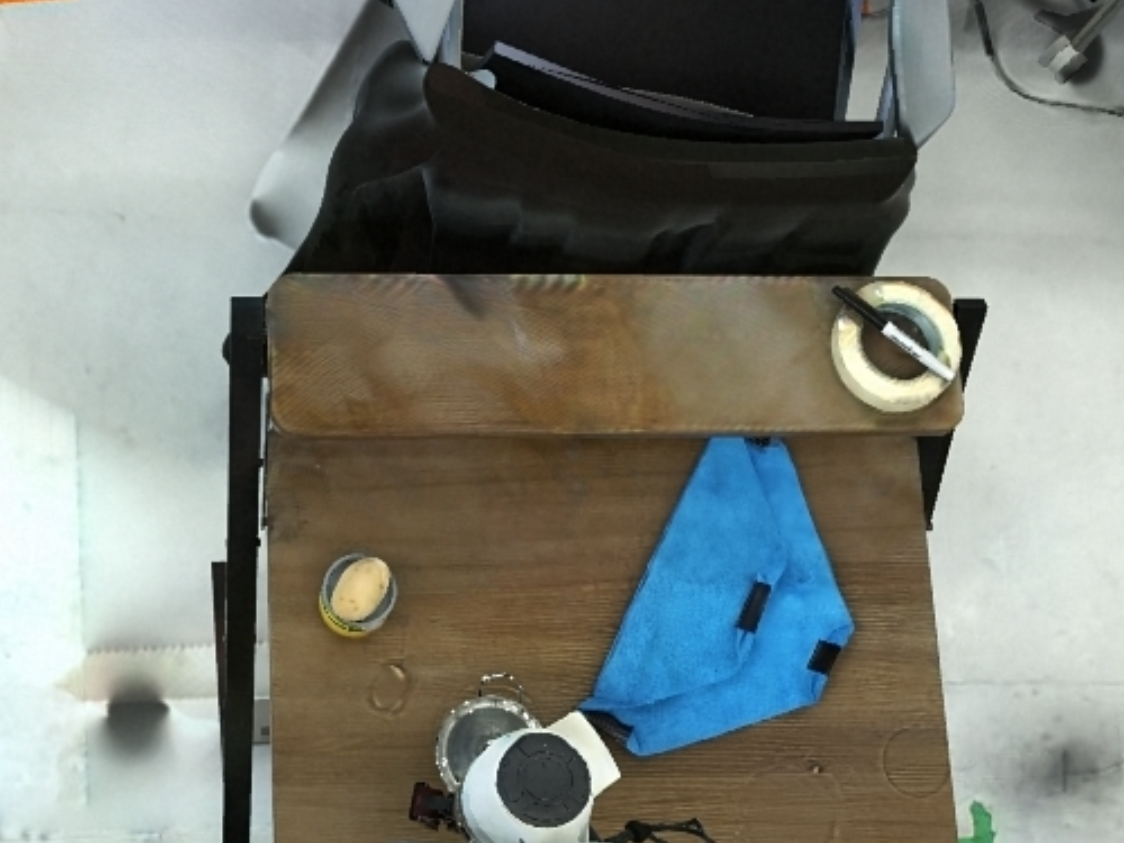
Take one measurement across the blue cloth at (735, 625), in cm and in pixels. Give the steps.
Actual size ≈ 27.5 cm
Edge pixels: (674, 748), (802, 493)
Size in the image = √((802 - 674)² + (748 - 493)²) = 285 px
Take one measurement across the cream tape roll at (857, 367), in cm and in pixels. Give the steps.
Actual size ≈ 10.3 cm
Edge pixels: (832, 337), (926, 402)
Size in the image = √((926 - 832)² + (402 - 337)²) = 114 px
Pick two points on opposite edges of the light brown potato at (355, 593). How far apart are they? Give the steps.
Actual size ≈ 6.1 cm
Edge pixels: (336, 613), (385, 564)
Size in the image = √((385 - 336)² + (613 - 564)²) = 69 px
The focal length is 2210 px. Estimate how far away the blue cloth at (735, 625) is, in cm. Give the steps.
Depth = focal length × actual size / size in the image = 2210 × 27.5 / 285 = 213.2 cm
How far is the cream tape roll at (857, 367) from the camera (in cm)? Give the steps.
Depth = focal length × actual size / size in the image = 2210 × 10.3 / 114 = 199.7 cm
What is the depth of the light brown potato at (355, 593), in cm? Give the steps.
Depth = focal length × actual size / size in the image = 2210 × 6.1 / 69 = 195.4 cm
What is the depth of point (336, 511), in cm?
202.7
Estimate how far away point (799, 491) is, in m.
2.096
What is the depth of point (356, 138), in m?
2.249
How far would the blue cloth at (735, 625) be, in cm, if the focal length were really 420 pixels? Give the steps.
Depth = focal length × actual size / size in the image = 420 × 27.5 / 285 = 40.5 cm
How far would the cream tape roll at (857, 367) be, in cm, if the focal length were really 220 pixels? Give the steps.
Depth = focal length × actual size / size in the image = 220 × 10.3 / 114 = 19.9 cm
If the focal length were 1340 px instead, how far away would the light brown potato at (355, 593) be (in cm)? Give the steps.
Depth = focal length × actual size / size in the image = 1340 × 6.1 / 69 = 118.5 cm
